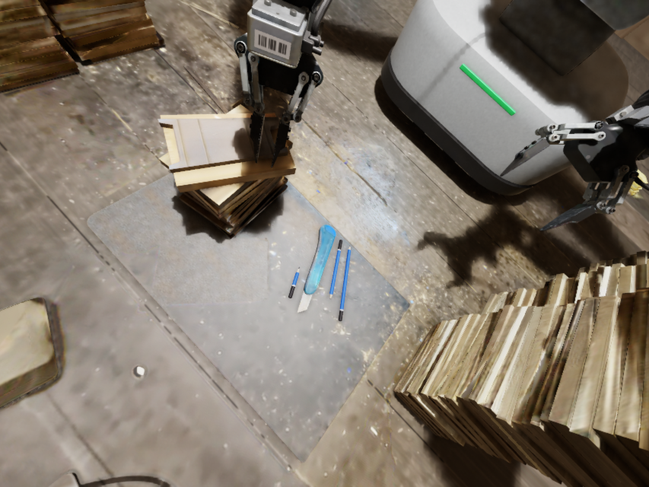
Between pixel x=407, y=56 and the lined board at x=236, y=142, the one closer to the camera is the lined board at x=236, y=142.
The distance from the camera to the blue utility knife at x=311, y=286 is 44.5 centimeters.
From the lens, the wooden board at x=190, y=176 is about 30.9 centimeters away.
